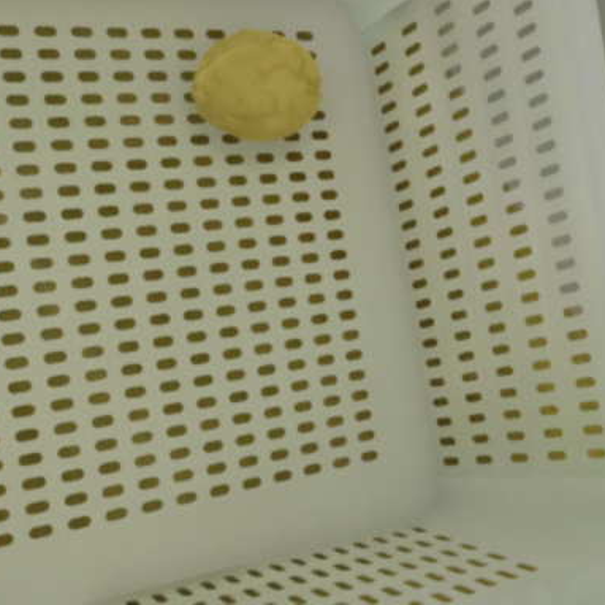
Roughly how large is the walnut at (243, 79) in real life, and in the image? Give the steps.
Actual size ≈ 4.3 cm
Edges: (201, 61), (316, 112)
Size in pixels = sqrt((316 - 201)^2 + (112 - 61)^2) = 126 px
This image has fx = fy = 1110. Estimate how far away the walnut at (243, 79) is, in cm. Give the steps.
Depth = focal length * actual size / size in pixels = 1110 * 4.3 / 126 = 37.9 cm
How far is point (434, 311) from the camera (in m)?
0.419
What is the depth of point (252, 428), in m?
0.388
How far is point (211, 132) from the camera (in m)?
0.391
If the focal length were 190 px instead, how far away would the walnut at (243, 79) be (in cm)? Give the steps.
Depth = focal length * actual size / size in pixels = 190 * 4.3 / 126 = 6.5 cm
